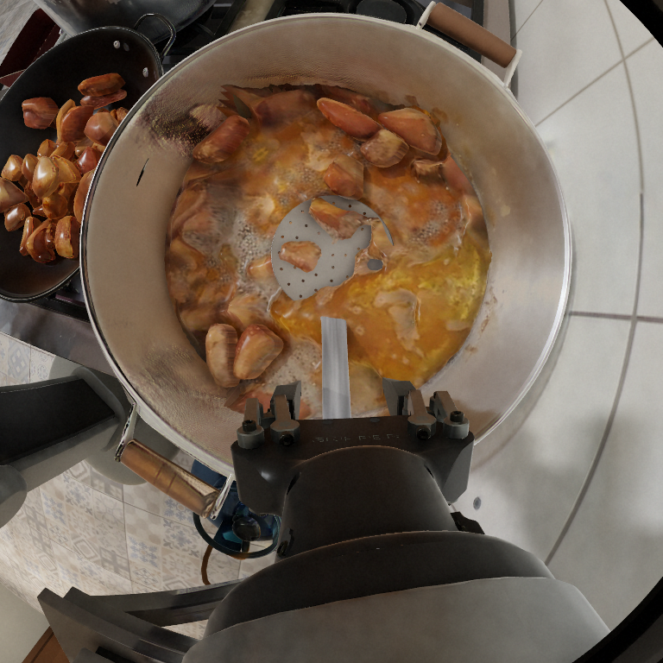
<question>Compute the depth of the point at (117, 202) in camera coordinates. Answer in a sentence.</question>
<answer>Its depth is about 0.226 m.</answer>
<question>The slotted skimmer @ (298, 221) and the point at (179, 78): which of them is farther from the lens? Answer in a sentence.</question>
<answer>The slotted skimmer @ (298, 221) lies farther out.</answer>
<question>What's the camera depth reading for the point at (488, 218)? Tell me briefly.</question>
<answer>Close to 0.300 m.</answer>
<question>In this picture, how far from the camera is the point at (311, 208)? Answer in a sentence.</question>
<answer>Its depth is about 0.285 m.</answer>
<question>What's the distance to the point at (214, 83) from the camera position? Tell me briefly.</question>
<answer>0.229 m, roughly.</answer>
